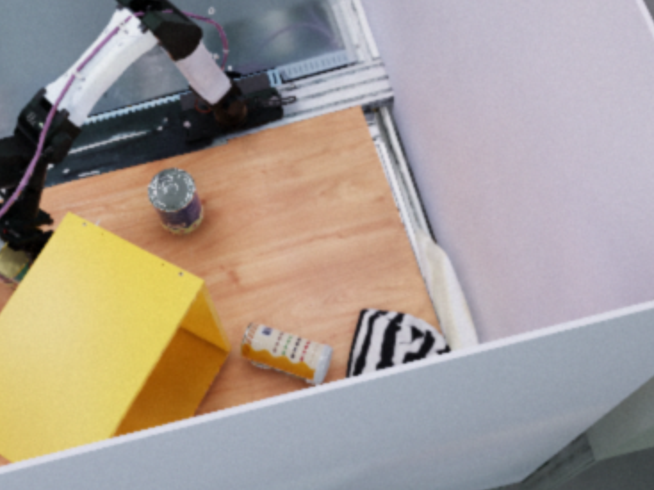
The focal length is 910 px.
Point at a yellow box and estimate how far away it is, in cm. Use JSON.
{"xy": [114, 362], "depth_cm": 126.7}
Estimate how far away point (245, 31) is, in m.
1.855
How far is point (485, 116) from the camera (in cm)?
120.3
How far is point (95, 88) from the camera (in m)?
1.361
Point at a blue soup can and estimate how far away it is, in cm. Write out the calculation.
Location: (177, 205)
Opposite edges: (162, 170), (190, 231)
Span in the image = √((190 - 162)² + (231 - 170)²) = 67 px
Actual span ≈ 13.0 cm
Depth = focal length · actual span / span in the image = 910 · 13.0 / 67 = 176.6 cm
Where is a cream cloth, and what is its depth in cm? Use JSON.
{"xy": [437, 266], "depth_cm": 157.7}
